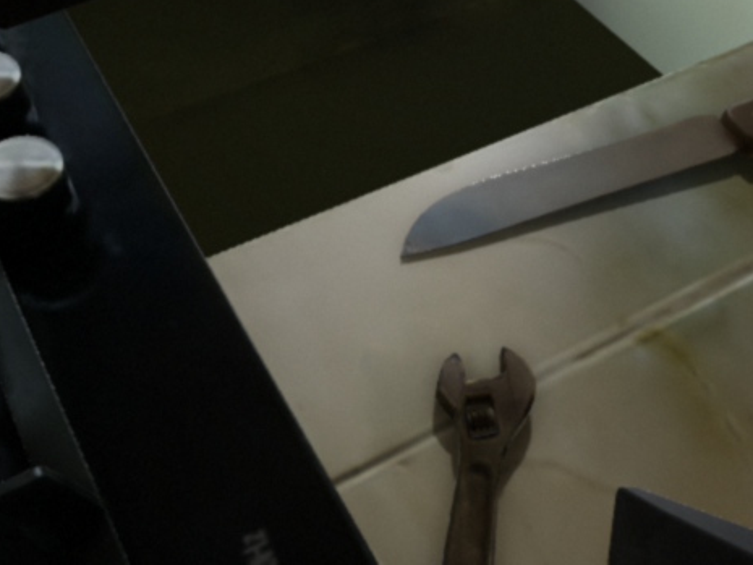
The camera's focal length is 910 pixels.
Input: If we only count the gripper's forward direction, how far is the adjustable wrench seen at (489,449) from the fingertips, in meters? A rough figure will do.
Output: Roughly 0.25 m
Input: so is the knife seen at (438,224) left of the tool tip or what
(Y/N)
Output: N
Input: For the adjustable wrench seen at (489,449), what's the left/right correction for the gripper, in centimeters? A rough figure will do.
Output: 8 cm to the right
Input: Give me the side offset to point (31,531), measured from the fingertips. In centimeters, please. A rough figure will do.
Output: 9 cm to the left
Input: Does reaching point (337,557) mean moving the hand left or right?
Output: Right
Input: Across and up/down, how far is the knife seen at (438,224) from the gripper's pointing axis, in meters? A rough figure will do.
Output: 0.07 m to the right; 0.06 m down
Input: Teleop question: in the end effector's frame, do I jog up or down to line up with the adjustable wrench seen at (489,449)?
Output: Down
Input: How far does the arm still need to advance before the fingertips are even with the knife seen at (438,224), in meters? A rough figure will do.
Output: Roughly 0.36 m
